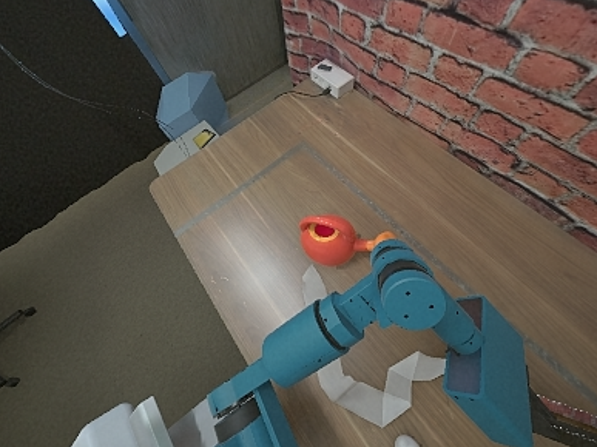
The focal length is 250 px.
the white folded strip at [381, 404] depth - 516 millimetres
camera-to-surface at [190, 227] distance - 686 millimetres
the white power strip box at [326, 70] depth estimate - 778 millimetres
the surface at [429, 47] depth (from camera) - 513 millimetres
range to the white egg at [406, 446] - 465 millimetres
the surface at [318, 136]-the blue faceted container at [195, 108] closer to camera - The surface at [318, 136]
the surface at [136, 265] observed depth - 1601 millimetres
